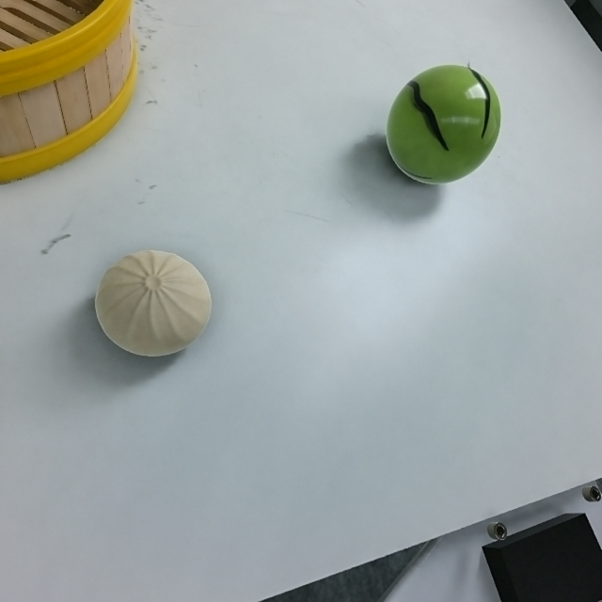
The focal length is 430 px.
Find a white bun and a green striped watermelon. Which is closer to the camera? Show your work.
White bun: at (166, 296), depth ≈ 18.8 cm
Green striped watermelon: at (443, 134), depth ≈ 26.6 cm
Depths: 18.8 < 26.6
Answer: white bun
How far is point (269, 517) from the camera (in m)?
0.196
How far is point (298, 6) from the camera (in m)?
0.379
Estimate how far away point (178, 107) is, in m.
0.287
